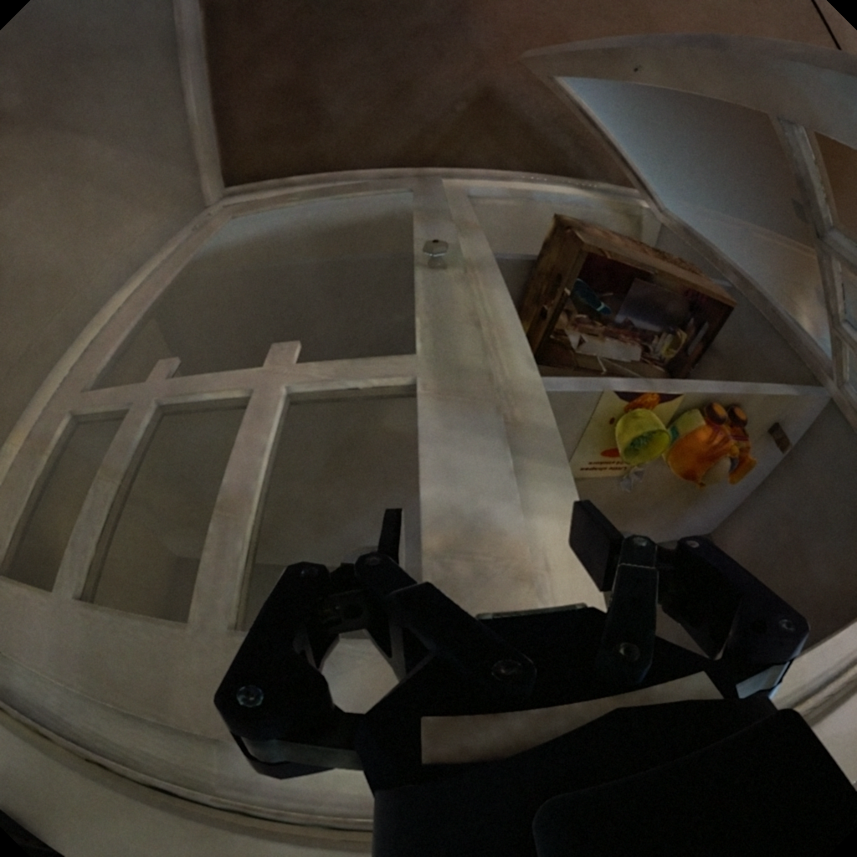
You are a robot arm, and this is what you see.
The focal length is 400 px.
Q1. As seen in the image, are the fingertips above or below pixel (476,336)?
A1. below

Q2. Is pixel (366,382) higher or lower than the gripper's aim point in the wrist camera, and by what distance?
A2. 4.0 cm up

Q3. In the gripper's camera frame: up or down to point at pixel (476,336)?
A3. up

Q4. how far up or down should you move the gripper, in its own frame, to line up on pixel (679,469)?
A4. 5.9 cm down

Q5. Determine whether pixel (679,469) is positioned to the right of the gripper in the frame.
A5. yes

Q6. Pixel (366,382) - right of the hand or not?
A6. no

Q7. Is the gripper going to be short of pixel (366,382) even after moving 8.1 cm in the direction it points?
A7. yes

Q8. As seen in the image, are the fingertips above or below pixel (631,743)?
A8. above

